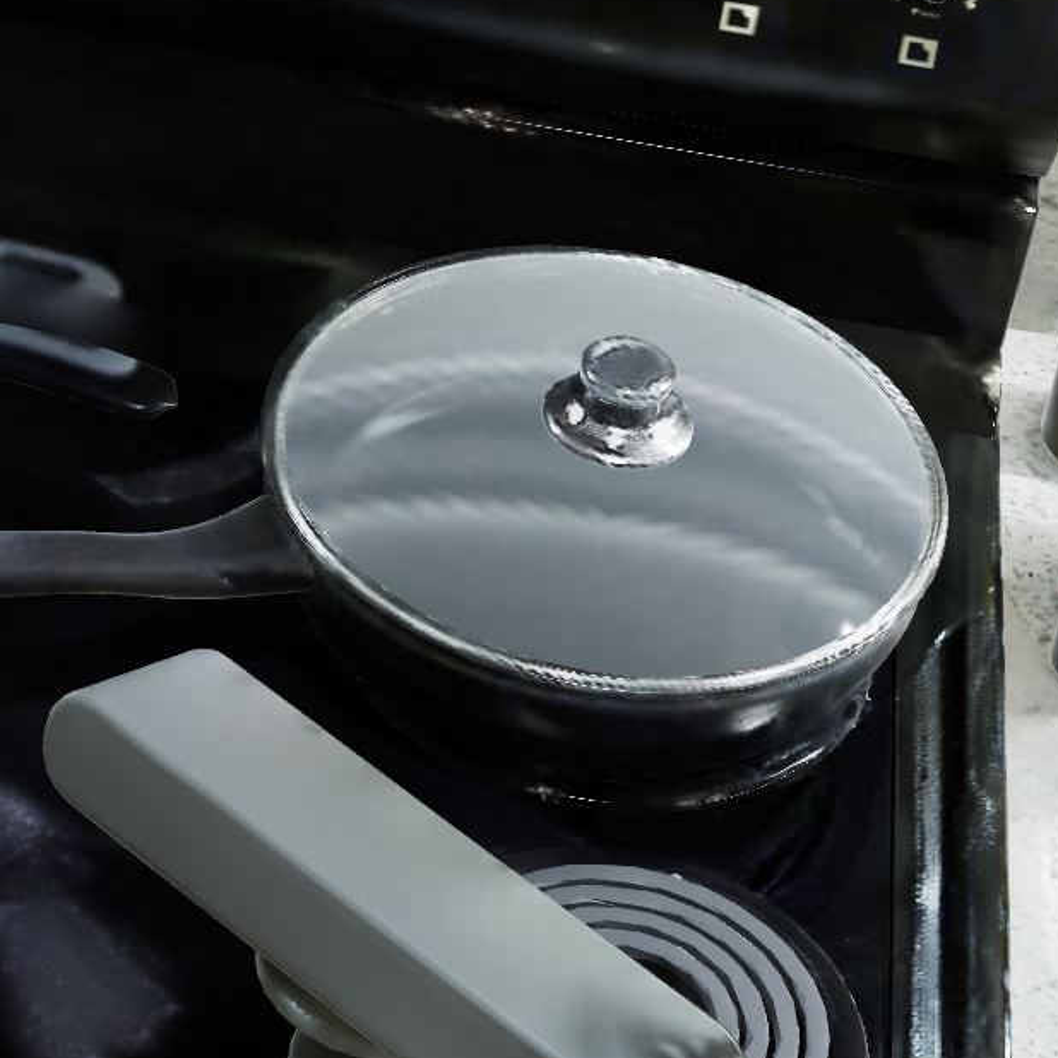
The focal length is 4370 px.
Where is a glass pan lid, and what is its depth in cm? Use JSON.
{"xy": [581, 422], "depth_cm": 169.0}
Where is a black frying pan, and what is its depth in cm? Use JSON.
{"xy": [269, 557], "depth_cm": 163.2}
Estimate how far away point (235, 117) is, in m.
1.855
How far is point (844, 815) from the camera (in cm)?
169.7
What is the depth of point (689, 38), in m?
1.815
